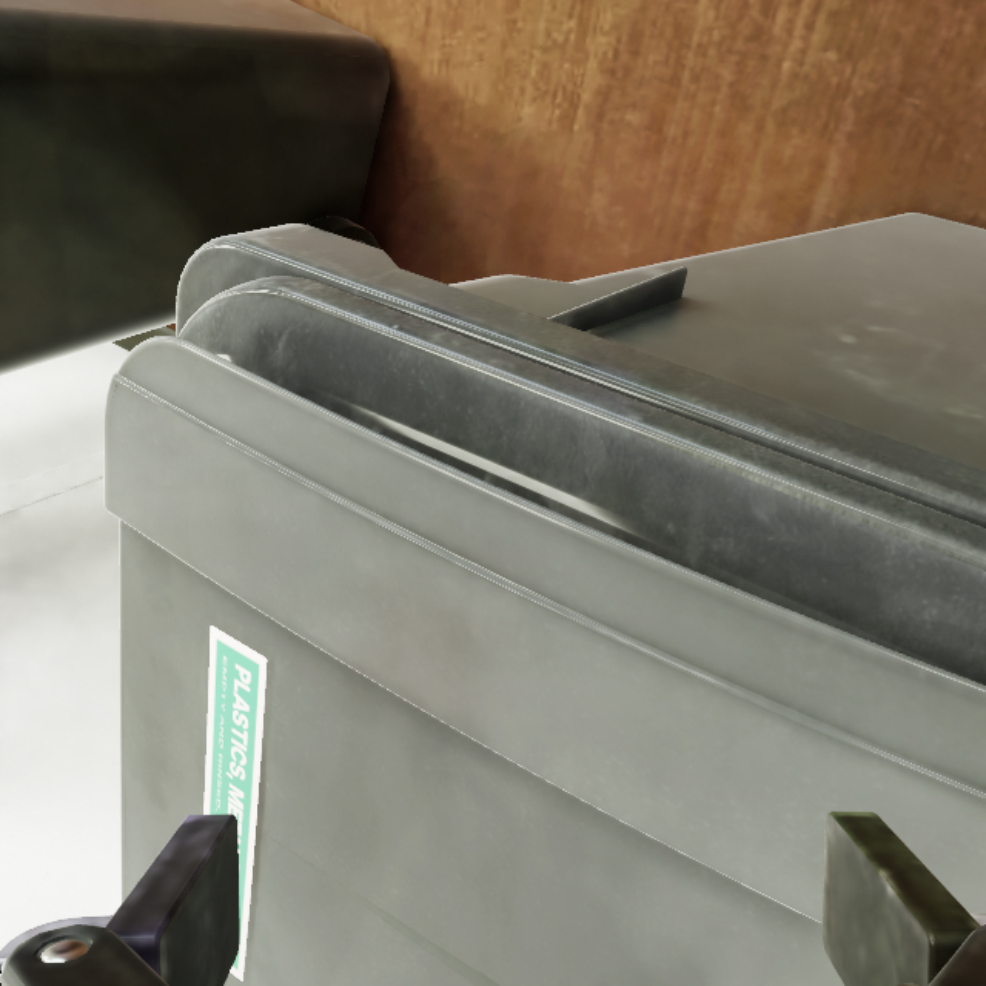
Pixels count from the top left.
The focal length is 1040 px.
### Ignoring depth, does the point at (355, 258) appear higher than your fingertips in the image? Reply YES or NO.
YES.

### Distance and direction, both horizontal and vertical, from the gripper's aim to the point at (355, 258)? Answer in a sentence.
Relative to where the gripper currently aims, the point at (355, 258) lies 59 mm left and 127 mm up.

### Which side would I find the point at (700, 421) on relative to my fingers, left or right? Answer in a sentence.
Relative to the gripper, the point at (700, 421) is on the right.

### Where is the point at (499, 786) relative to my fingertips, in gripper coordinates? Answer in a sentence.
Using the gripper's own axes, the move from the fingertips to the point at (499, 786) is 3 mm left, 59 mm down and 183 mm forward.

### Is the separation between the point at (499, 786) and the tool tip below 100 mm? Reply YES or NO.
NO

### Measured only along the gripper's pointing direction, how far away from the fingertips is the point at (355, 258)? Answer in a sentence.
Along the gripper's pointing direction, the point at (355, 258) lies ahead of the fingertips by 248 mm.

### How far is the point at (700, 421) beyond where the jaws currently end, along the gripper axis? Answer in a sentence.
The gripper's remaining advance to be level with the point at (700, 421) is 159 mm.

